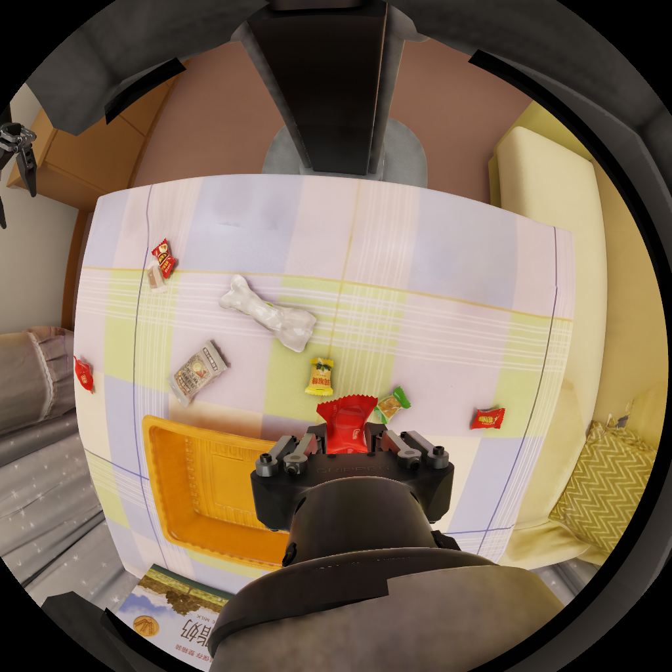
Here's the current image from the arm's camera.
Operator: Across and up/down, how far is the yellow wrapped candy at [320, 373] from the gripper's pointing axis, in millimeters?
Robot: In the tool frame, pointing the fingers straight at the yellow wrapped candy at [320, 373] calls for a shift of 24 millimeters left and 34 millimeters up.
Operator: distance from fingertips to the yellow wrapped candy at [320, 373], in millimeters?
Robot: Around 86 millimeters to the yellow wrapped candy at [320, 373].
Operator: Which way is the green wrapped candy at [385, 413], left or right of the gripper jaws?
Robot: The answer is right.
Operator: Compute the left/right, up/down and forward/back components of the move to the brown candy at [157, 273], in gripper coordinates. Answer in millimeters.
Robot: In the gripper frame, the offset from the fingertips to the brown candy at [157, 273] is 240 millimeters left, 156 millimeters up and 74 millimeters forward.
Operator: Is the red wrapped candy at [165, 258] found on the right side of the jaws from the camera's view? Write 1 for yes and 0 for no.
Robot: 0
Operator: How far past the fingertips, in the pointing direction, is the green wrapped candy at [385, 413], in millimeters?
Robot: 72 millimeters from the fingertips.
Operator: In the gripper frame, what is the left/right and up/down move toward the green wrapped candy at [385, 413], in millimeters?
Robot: The alignment correction needed for the green wrapped candy at [385, 413] in the gripper frame is 48 millimeters right and 10 millimeters down.
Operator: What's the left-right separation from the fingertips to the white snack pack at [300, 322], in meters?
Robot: 0.047 meters left, roughly.
